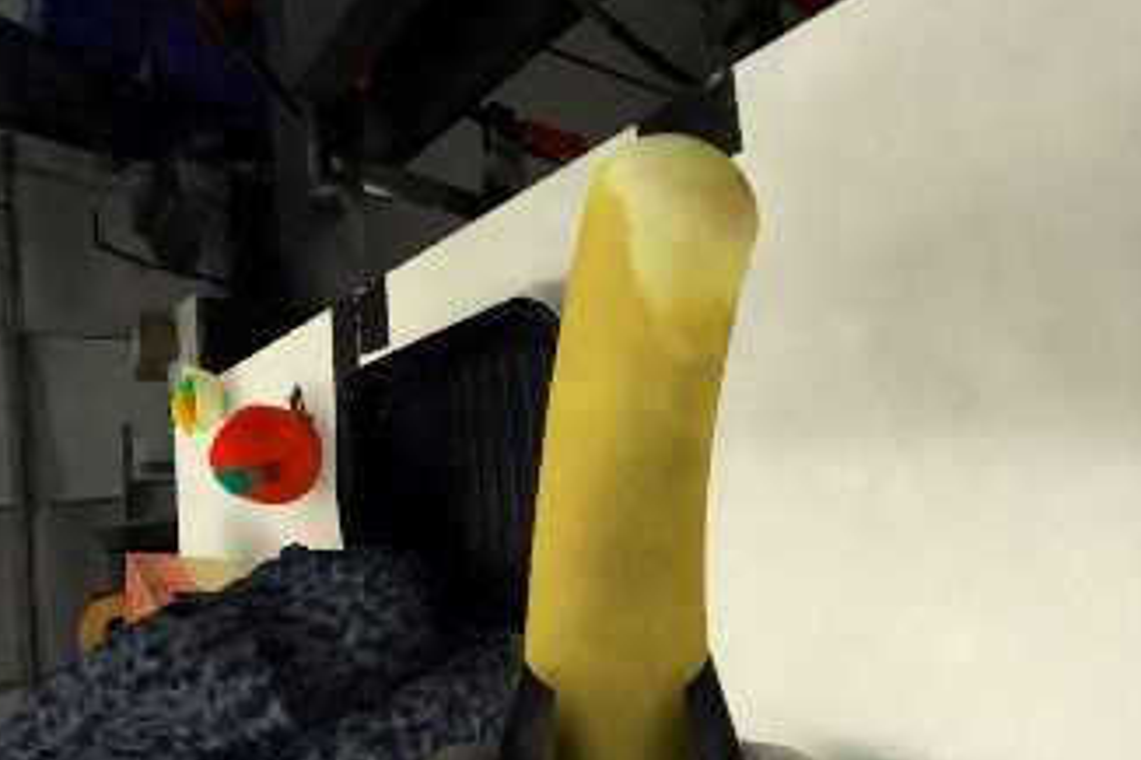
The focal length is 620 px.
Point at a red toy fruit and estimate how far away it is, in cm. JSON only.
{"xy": [271, 467], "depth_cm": 48.5}
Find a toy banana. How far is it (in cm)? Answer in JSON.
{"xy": [621, 705], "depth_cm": 9.9}
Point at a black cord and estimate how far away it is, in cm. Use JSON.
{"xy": [593, 8], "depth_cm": 26.0}
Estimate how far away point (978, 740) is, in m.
0.18
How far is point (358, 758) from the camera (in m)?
0.24
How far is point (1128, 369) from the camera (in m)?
0.15
